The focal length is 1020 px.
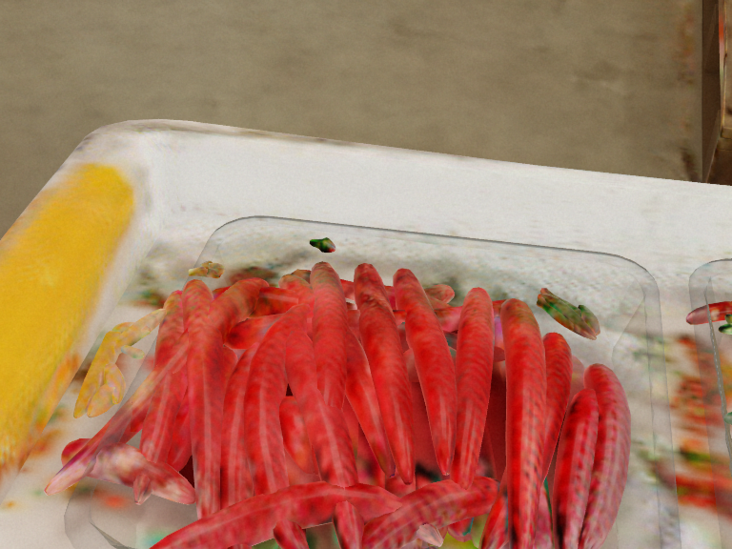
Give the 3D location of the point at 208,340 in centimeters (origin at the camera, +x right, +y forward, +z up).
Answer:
(-3.9, 25.4, -1.6)

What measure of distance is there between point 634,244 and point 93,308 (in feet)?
0.532

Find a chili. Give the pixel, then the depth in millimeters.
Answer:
(527, 336), 250 millimeters

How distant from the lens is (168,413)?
0.242m

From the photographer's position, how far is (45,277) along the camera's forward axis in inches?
10.45

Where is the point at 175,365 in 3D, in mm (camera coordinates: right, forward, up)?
(-47, 251, -22)

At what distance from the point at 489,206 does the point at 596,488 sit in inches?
4.42

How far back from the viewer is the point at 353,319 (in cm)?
26.5

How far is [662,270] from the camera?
0.318m

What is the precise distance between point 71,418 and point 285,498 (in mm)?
74

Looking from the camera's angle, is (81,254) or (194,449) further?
(81,254)

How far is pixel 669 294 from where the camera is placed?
1.012ft

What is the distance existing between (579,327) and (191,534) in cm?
11.2

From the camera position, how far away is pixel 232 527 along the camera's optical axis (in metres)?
0.218

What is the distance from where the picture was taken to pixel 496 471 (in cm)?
23.5

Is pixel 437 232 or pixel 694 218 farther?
pixel 437 232

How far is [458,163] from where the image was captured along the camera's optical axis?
31.5 cm

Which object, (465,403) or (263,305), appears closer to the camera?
(465,403)
